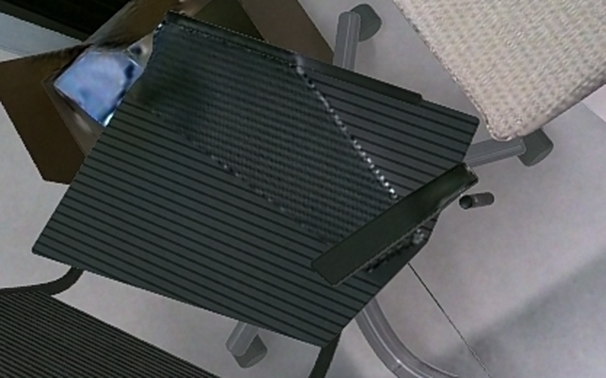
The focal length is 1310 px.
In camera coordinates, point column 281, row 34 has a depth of 2.0 meters.
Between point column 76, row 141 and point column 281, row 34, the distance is 0.4 meters.
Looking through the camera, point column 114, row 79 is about 2.0 meters away.
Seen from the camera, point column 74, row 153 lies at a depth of 2.0 meters.
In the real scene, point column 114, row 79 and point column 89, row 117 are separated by 0.1 meters, point to point.
